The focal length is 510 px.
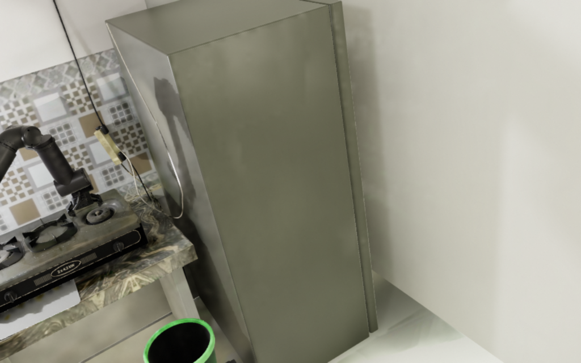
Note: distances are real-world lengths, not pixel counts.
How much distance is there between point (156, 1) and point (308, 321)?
174.1 centimetres

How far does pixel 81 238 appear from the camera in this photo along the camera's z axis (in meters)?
2.24

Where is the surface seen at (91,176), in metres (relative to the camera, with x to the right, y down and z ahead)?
(-1.027, -0.025, 2.640)

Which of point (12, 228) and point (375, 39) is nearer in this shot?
point (375, 39)

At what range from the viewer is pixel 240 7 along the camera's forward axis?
2128 millimetres

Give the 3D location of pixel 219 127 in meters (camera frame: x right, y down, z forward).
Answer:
(-0.256, -0.194, 1.856)

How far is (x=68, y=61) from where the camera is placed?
94.23 inches

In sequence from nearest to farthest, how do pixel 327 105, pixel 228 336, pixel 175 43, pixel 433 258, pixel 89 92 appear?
pixel 175 43 < pixel 327 105 < pixel 89 92 < pixel 433 258 < pixel 228 336

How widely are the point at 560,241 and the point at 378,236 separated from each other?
121.2cm

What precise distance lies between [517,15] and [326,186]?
3.205ft

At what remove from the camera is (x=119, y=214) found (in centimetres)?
237.7

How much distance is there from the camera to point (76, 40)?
2381mm

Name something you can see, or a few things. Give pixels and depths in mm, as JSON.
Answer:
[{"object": "black pan support", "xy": [42, 245], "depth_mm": 2216}, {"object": "beige rectangular block", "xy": [110, 150], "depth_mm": 2573}, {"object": "burner cap", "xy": [97, 219], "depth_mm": 2356}]

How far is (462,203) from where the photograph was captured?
7.587 ft

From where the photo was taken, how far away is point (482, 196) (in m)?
2.19

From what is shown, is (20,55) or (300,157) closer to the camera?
(300,157)

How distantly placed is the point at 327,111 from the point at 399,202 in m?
0.87

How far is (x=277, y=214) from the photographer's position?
2.14 metres
